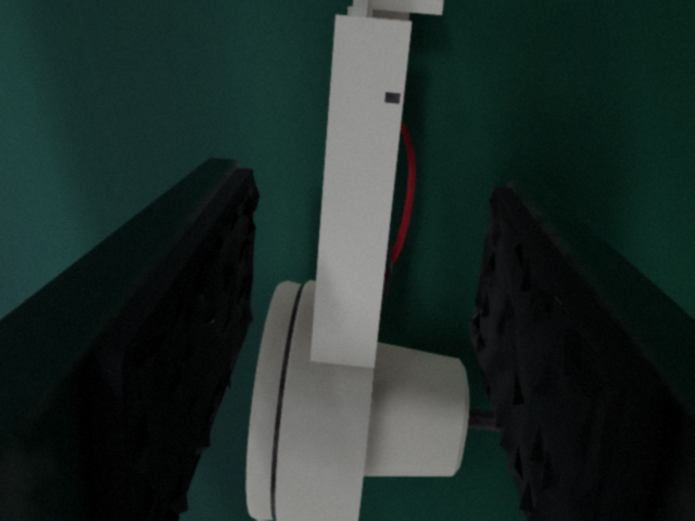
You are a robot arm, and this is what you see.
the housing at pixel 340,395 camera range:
11 cm
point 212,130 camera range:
16 cm
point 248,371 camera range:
18 cm
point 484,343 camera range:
9 cm
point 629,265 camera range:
6 cm
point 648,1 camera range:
9 cm
